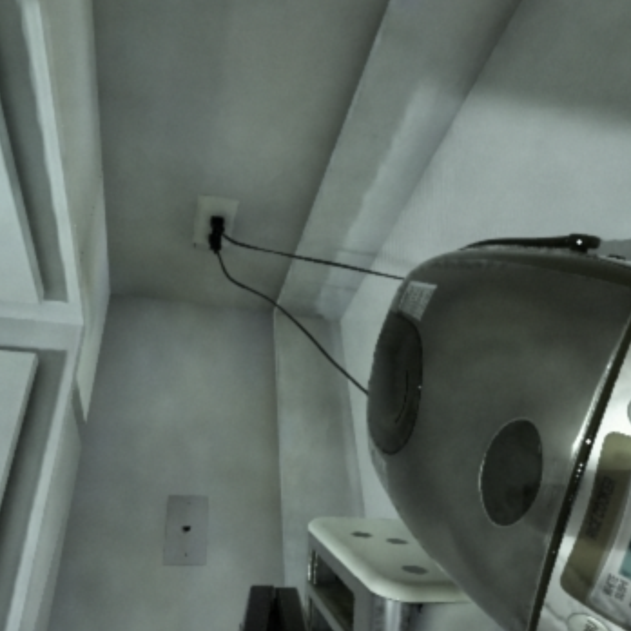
[request] Can you tell if point (x=232, y=171) is closer to the camera than point (x=343, y=414)? (Y/N)
[reply] Y
[request] Is point (x=454, y=173) set back farther from the camera than point (x=539, y=506)? (Y/N)
[reply] Y
[request] Estimate the camera's range to point (x=162, y=80). I need it in centimetres.
[reply] 71 centimetres
[request] depth of point (x=278, y=430)
I need it in centimetres.
[reply] 98 centimetres
